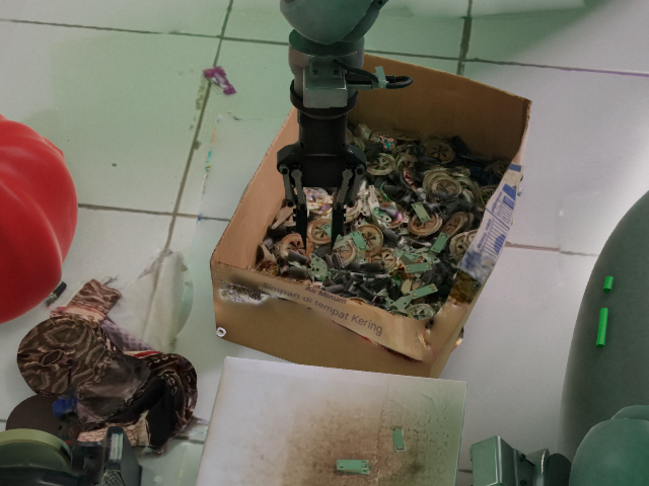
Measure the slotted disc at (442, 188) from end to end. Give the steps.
Real span: about 3.7 cm
Endpoints: (429, 188), (462, 188)
Span in the image = 462 - 429 = 33 px
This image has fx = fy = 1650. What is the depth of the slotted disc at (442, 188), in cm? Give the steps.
Depth = focal length * real span / span in the image = 1650 * 3.7 / 33 = 185.0 cm
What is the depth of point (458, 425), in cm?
153.4
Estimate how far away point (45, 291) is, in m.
1.748
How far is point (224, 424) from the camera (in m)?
1.539
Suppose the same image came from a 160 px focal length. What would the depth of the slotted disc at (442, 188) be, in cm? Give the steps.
Depth = focal length * real span / span in the image = 160 * 3.7 / 33 = 17.9 cm
